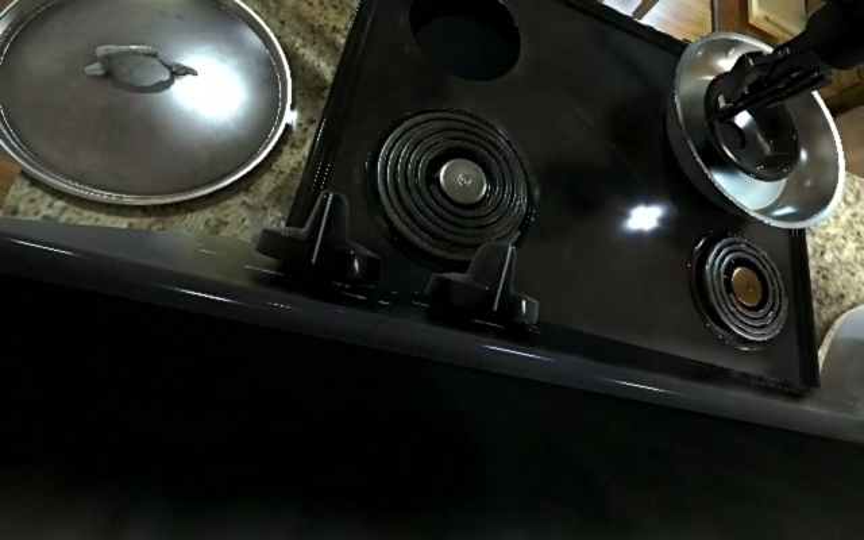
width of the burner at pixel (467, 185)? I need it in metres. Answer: About 0.152 m, judging by the image.
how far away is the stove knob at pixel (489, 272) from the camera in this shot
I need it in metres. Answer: Maybe 0.136 m.
